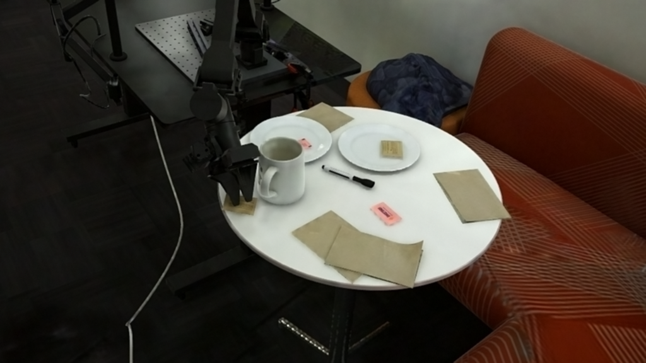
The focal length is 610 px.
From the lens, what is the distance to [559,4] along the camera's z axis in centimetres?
185.4

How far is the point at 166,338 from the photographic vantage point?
180.8 centimetres

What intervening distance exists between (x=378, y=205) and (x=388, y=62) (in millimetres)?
1043

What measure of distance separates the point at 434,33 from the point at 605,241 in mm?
1073

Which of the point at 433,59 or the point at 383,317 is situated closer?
the point at 383,317

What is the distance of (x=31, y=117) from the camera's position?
266.7cm

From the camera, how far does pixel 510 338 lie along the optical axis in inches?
52.66

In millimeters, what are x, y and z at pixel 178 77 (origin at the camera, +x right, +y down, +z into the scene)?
(-375, -271, 1585)

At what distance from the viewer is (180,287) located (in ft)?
6.123

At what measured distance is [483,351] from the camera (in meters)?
1.315

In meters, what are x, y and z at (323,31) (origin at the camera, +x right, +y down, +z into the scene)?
(0.005, -0.721, 2.933)

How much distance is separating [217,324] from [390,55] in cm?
135.4

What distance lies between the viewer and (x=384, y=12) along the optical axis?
252.7 centimetres

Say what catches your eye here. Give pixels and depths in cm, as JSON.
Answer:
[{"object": "brown paper", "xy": [371, 257], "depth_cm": 112.2}, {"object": "white plate", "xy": [358, 140], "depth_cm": 142.4}, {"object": "white mug", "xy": [282, 188], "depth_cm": 120.1}]

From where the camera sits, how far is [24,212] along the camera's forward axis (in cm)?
219.1

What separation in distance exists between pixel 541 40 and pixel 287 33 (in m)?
0.751

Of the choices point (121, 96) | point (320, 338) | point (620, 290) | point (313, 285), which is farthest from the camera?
point (313, 285)

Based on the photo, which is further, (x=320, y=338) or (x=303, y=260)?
(x=320, y=338)
